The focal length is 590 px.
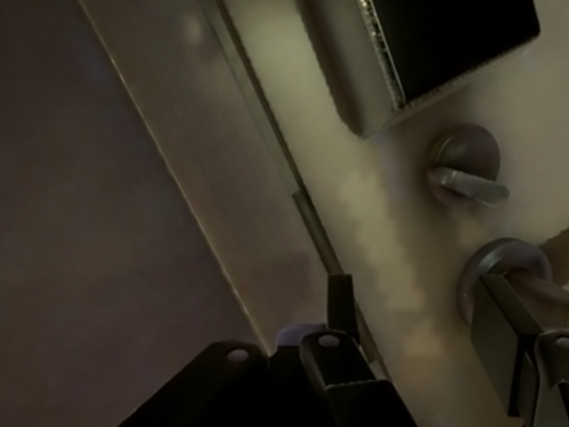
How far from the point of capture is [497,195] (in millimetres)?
256

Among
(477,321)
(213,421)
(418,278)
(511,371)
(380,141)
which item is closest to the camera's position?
(213,421)

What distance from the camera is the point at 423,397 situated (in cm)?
29.2

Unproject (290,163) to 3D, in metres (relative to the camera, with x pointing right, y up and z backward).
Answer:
(0.003, 0.021, -0.251)

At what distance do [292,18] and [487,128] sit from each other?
10.5 centimetres

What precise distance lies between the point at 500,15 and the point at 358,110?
6.3cm

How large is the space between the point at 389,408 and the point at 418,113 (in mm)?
185

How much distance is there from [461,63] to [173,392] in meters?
0.166

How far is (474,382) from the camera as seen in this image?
0.985 ft

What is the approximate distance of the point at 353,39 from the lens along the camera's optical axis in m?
0.217

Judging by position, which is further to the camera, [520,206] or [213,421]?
[520,206]

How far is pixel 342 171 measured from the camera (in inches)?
9.89

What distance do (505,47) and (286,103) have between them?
86mm

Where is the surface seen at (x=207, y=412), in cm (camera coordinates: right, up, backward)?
(-1.3, -3.4, -10.0)

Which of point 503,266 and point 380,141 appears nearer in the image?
point 380,141

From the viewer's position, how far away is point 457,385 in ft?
0.974

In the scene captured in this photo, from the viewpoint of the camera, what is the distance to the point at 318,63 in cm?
23.8

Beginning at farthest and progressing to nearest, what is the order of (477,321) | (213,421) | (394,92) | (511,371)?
(394,92)
(477,321)
(511,371)
(213,421)

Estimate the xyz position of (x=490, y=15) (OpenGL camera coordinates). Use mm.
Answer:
(76, 73, -216)

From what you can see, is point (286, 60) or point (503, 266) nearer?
point (286, 60)

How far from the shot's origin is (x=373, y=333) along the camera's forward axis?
0.274 m

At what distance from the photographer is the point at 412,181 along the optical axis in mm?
263

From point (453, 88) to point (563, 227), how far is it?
4.50 inches
